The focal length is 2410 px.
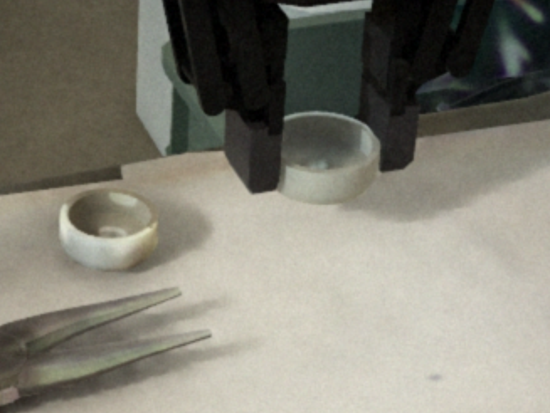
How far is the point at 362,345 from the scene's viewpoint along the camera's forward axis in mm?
571

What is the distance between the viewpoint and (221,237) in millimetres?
606

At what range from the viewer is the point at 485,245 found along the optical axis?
0.609 metres

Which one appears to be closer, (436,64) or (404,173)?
(436,64)

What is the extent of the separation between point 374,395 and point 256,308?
0.043 meters

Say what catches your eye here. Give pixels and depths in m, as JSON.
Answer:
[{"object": "round cap", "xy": [328, 160], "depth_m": 0.601}]

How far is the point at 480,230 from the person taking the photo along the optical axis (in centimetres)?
61.5

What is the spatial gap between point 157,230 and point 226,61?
4.7 centimetres

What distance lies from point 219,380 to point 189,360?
10mm

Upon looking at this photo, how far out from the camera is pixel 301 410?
1.798ft

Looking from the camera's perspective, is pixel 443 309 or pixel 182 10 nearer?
pixel 182 10

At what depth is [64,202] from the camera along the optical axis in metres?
0.615

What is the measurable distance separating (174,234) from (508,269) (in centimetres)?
8.4

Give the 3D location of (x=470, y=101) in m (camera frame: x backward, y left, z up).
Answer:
(-1.733, -0.140, 0.075)

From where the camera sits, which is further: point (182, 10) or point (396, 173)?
point (396, 173)

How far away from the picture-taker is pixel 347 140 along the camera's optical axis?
0.606 m

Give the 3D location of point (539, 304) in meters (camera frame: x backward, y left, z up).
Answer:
(-0.589, -0.065, -0.024)

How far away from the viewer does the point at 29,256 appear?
0.594 metres
